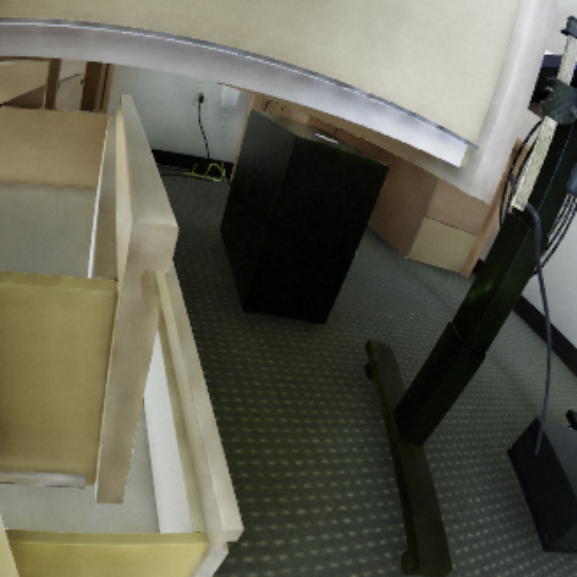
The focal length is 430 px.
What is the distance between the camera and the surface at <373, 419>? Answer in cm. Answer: about 90.3 cm
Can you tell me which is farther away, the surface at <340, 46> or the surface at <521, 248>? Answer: the surface at <521, 248>
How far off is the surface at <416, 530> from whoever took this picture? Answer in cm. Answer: about 57.3 cm
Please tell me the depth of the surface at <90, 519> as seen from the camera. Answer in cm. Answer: about 42.0 cm
